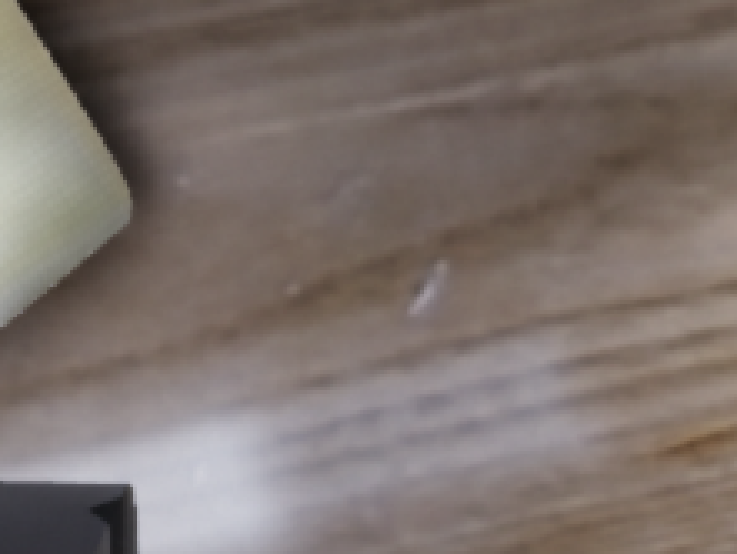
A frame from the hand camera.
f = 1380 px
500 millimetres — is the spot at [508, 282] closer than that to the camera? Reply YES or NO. YES
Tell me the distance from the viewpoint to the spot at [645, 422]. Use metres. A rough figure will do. 0.21
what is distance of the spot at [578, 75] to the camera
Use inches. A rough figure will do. 8
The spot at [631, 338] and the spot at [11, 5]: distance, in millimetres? 102
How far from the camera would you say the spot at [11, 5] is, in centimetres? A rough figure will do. 18
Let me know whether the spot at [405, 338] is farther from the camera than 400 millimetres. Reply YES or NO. NO
